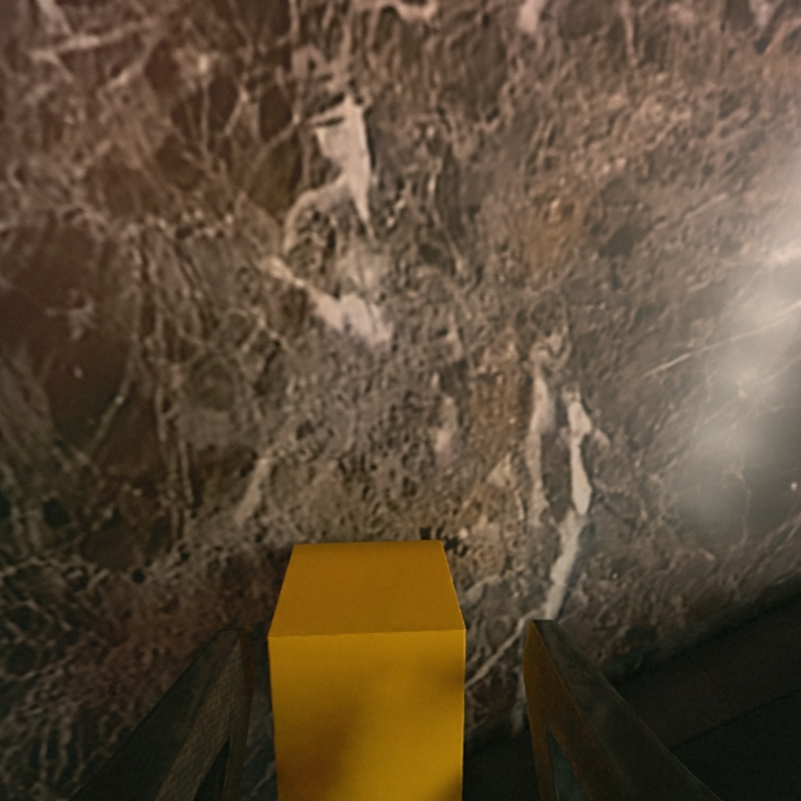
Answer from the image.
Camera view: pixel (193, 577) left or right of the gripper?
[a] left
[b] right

[a] left

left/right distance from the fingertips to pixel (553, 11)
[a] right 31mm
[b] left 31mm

[a] right 31mm

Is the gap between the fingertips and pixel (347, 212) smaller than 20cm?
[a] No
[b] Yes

[b] Yes

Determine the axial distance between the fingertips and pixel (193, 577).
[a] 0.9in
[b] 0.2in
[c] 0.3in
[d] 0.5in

[a] 0.9in

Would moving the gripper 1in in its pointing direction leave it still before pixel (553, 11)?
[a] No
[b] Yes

[b] Yes

